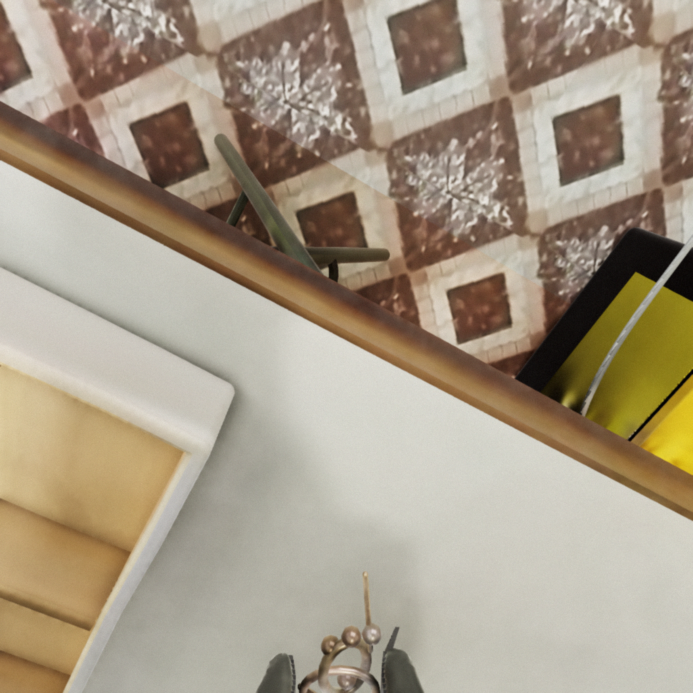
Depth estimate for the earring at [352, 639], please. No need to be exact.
3 in
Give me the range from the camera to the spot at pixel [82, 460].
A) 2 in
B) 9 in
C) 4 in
C) 4 in
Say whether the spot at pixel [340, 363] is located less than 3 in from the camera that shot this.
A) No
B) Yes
A) No
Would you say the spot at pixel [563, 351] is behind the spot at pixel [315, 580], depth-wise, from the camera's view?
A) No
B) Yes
B) Yes
